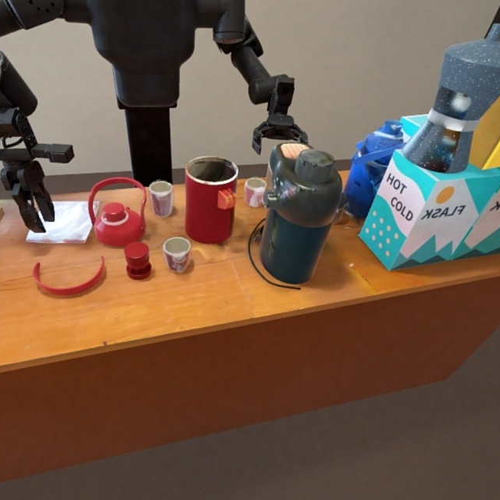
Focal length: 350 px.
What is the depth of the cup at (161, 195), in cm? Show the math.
Real size ~ 10.8 cm
Edge pixels: (161, 180), (161, 217)
Apparent size = 217 - 180 = 37 px
Distance from the camera = focal length * real size / apparent size = 350 * 10.8 / 37 = 102.2 cm
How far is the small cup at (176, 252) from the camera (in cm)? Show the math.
Real size ~ 8.9 cm
Edge pixels: (176, 236), (176, 272)
Apparent size = 272 - 236 = 36 px
Distance from the camera = focal length * real size / apparent size = 350 * 8.9 / 36 = 86.5 cm
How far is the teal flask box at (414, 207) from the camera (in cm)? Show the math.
Real size ~ 24.6 cm
Edge pixels: (377, 192), (468, 230)
Apparent size = sqrt((468 - 377)**2 + (230 - 192)**2) = 99 px
Distance from the camera = focal length * real size / apparent size = 350 * 24.6 / 99 = 87.0 cm
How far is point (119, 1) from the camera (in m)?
0.810
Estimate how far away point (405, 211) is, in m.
0.841
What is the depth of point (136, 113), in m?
1.174
